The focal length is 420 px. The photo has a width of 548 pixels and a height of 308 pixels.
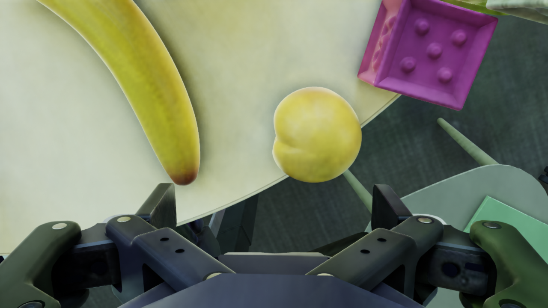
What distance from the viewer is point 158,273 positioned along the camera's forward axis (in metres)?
0.11

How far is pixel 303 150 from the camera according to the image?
0.829 ft

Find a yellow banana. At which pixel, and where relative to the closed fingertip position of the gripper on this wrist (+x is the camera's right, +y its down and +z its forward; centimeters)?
[167, 92], offset (-6.7, -5.8, 6.5)

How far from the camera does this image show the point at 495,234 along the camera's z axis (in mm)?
129

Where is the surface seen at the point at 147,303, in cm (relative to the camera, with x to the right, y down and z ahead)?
(-3.0, 3.6, 10.1)

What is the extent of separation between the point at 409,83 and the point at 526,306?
0.562ft

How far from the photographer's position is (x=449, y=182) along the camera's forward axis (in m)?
0.99

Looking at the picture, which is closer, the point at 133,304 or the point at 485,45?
the point at 133,304

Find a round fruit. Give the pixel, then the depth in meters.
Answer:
[316, 152], 0.251 meters

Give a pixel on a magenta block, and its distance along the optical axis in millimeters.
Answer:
(423, 48), 242 millimeters

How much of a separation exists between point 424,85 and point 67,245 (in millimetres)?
204

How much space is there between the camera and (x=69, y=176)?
31.7cm

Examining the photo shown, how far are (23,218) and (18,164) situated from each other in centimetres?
4.4

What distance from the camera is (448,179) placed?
0.99 metres

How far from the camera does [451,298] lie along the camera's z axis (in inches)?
42.21

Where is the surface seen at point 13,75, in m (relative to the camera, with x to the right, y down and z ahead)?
(-0.184, -0.056, 0.297)

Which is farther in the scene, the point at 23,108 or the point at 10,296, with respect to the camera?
the point at 23,108

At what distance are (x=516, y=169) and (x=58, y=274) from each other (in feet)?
3.46

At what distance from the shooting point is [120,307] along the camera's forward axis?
0.10 metres

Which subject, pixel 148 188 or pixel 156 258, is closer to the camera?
pixel 156 258
